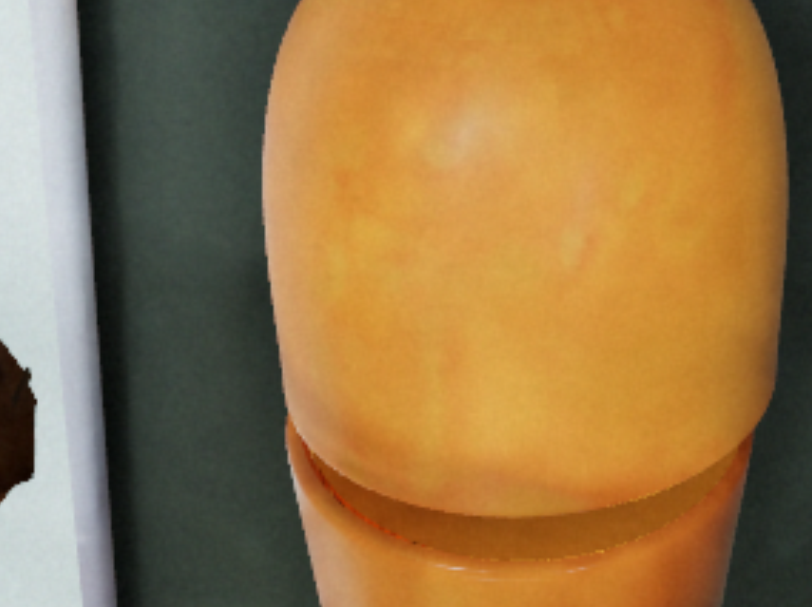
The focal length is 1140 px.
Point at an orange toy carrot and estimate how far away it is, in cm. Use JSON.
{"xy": [468, 101], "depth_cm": 6.5}
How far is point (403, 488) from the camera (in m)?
0.078
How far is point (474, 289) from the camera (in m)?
0.068
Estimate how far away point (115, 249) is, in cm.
11.1
